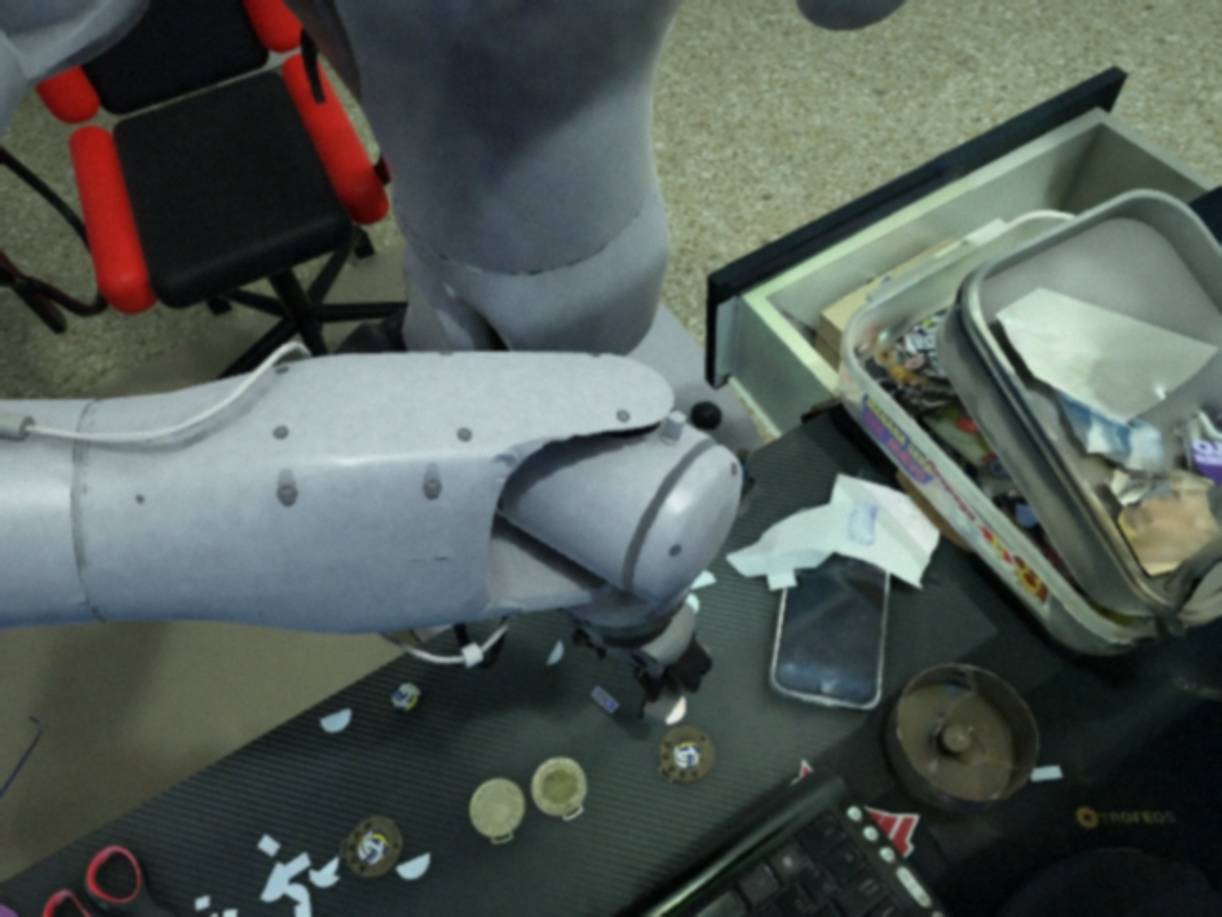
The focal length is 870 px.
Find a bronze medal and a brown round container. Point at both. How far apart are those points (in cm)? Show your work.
Bronze medal: at (692, 755), depth ≈ 58.8 cm
Brown round container: at (970, 753), depth ≈ 57.3 cm
Gap across the image ≈ 18.2 cm
Depth gap = 58.8 - 57.3 = 1.5 cm
Total distance = √(gap across the image² + depth gap²) = √(18.2² + 1.5²) = 18.3 cm
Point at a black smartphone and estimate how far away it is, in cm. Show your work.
Pixel: (812, 618)
Edges: (777, 622), (883, 637)
Size in pixels = √((883 - 777)² + (637 - 622)²) = 107 px
Physical size ≈ 7.4 cm
Depth = focal length × physical size / size in pixels = 870 × 7.4 / 107 = 60.2 cm
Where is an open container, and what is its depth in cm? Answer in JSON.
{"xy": [1001, 415], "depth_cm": 56.9}
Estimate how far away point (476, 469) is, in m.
0.31
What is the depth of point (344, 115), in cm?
151.7
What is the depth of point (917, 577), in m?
0.63
